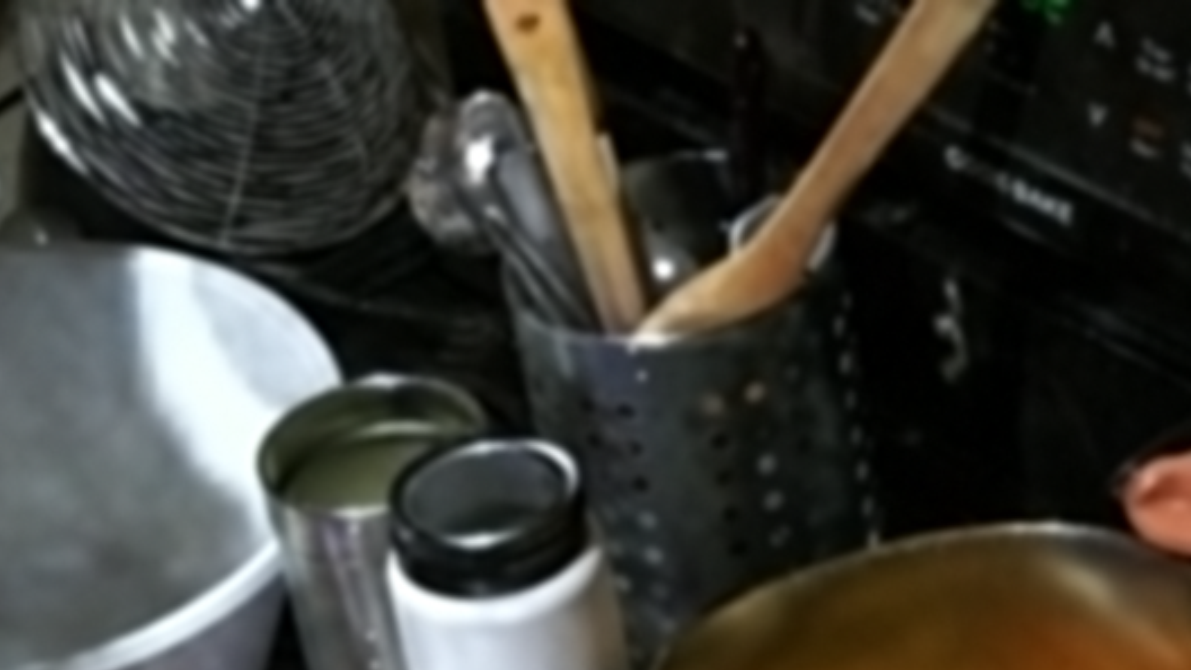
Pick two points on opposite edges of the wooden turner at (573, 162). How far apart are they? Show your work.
True size ≈ 2.3 cm
Opposite edges: (548, 172), (611, 148)
Size in pixels = √((611 - 548)² + (172 - 148)²) = 67 px
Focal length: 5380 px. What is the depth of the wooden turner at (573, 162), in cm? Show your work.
Distance from the camera = focal length × true size / size in pixels = 5380 × 2.3 / 67 = 184.7 cm
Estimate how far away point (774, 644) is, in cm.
178.5
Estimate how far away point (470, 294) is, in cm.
221.6
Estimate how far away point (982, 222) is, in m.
2.00
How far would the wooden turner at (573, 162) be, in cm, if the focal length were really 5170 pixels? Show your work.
Distance from the camera = focal length × true size / size in pixels = 5170 × 2.3 / 67 = 177.5 cm
